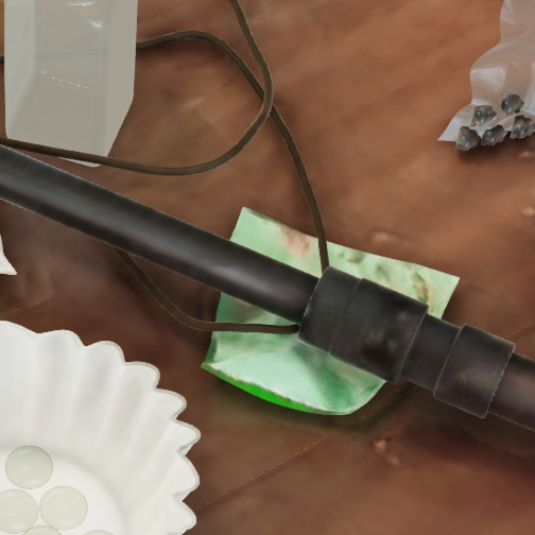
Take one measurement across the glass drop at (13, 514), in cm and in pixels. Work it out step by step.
Physical size ≈ 1.7 cm
Edges: (13, 489), (13, 533)
Size in pixels = 533 − 489 = 44 px
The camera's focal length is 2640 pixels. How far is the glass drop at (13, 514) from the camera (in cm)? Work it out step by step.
Distance from the camera = focal length × physical size ÷ size in pixels = 2640 × 1.7 ÷ 44 = 102.0 cm
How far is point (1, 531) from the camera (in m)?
0.96
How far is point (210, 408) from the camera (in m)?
1.00
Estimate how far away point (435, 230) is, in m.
1.05
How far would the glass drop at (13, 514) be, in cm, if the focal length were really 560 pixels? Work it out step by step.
Distance from the camera = focal length × physical size ÷ size in pixels = 560 × 1.7 ÷ 44 = 21.6 cm
